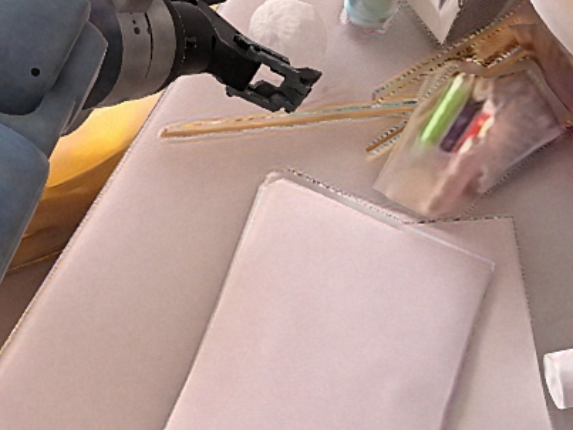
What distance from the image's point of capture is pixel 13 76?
41.7 centimetres

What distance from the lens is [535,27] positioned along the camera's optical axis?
69.6 centimetres

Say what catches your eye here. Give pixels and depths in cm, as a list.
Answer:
- white paper sheets (303,407): 63.2 cm
- small jar (370,7): 73.6 cm

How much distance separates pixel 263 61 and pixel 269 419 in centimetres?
25.6

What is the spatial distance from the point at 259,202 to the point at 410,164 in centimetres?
12.8

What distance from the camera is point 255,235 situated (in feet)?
2.243

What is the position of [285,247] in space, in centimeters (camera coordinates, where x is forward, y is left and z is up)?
(68.0, 0.1, -2.5)

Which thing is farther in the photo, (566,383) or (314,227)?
(314,227)

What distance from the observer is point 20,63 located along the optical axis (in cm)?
41.6

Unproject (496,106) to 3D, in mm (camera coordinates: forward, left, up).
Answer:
(725, -178, 92)

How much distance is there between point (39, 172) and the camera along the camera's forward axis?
1.267 ft

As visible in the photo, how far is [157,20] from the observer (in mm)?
512

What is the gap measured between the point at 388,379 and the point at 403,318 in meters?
0.049

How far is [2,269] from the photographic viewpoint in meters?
0.356

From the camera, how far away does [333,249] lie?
68.0cm

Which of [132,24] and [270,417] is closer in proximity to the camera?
[132,24]

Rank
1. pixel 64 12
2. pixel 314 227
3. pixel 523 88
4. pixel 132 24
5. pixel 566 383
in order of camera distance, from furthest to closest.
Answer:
pixel 523 88, pixel 314 227, pixel 566 383, pixel 132 24, pixel 64 12

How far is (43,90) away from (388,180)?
344mm
